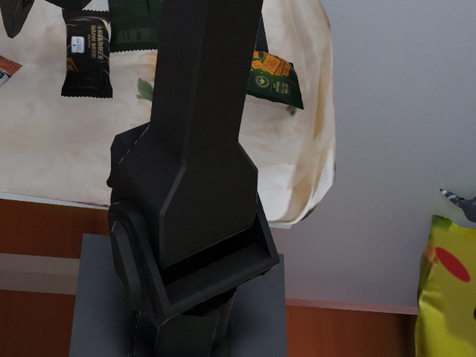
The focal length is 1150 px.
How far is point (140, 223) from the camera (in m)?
0.647
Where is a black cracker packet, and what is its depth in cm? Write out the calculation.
Pixel: (92, 75)
Opposite edges: (66, 52), (109, 53)
Apparent size = sqrt((109 - 66)^2 + (53 - 52)^2) = 43 px
Physical size: about 3.4 cm
Depth = focal length * physical size / apparent size = 1150 * 3.4 / 43 = 90.9 cm
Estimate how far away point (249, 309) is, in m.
0.764
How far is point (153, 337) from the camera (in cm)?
71.6
